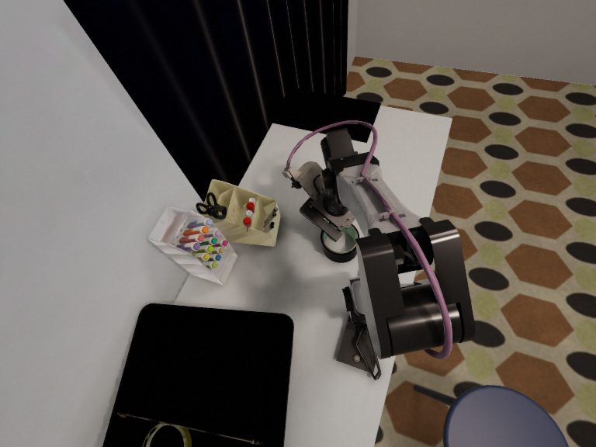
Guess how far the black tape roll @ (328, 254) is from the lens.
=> 738 millimetres.
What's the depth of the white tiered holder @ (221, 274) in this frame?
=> 771 millimetres.
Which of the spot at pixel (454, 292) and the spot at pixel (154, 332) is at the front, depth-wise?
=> The spot at pixel (454, 292).
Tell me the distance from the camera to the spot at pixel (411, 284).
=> 378 millimetres.
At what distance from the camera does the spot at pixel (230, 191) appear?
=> 768 millimetres.
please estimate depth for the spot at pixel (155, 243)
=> 612 millimetres.
